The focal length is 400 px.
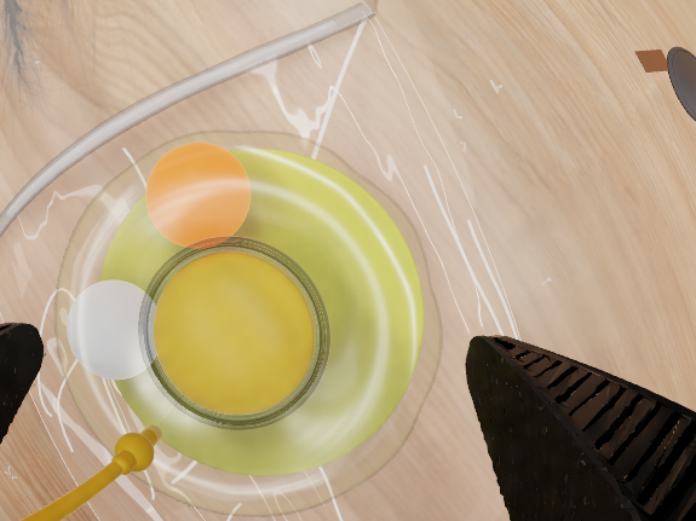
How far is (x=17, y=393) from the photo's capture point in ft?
0.20

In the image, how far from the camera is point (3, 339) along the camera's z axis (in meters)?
0.06

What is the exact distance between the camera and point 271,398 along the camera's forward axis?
71 mm

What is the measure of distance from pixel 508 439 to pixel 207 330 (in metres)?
0.06

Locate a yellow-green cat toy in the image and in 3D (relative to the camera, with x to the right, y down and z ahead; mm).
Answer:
[183,305], at (-30, 8, 68)

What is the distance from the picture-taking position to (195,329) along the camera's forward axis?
0.219 ft

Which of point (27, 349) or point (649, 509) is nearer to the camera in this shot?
point (649, 509)

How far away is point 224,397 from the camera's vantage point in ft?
0.23

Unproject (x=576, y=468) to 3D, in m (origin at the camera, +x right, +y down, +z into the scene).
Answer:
(0.028, 0.025, 0.038)

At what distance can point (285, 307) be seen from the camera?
0.07 metres

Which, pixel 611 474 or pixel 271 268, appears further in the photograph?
pixel 271 268

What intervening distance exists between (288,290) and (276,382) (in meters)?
0.02

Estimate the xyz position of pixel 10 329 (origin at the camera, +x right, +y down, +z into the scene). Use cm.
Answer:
(-6.9, 1.5, 5.9)

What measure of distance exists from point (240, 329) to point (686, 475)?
0.251 ft

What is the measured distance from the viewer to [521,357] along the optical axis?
63 mm

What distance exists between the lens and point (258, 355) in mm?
68
